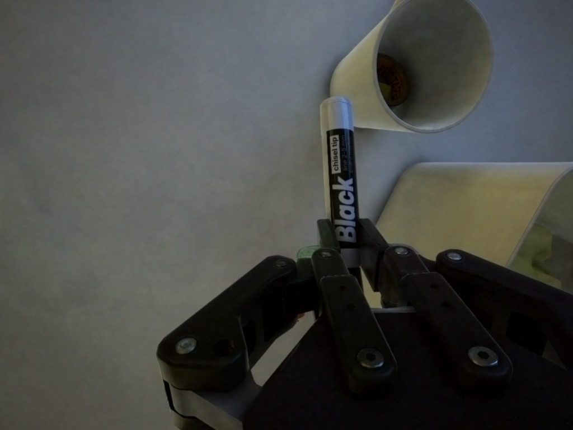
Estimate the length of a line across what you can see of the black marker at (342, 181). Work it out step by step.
True size ≈ 1.7 cm
Opposite edges: (323, 183), (356, 181)
Size in the image = √((356 - 323)² + (183 - 181)²) = 33 px
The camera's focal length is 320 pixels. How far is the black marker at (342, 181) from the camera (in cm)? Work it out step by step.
Depth = focal length · true size / size in the image = 320 · 1.7 / 33 = 16.5 cm
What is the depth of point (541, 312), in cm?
9.6
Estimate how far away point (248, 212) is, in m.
0.305
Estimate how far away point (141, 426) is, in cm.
33.5
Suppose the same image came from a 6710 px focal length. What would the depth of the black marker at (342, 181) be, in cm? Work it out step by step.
Depth = focal length · true size / size in the image = 6710 · 1.7 / 33 = 345.7 cm
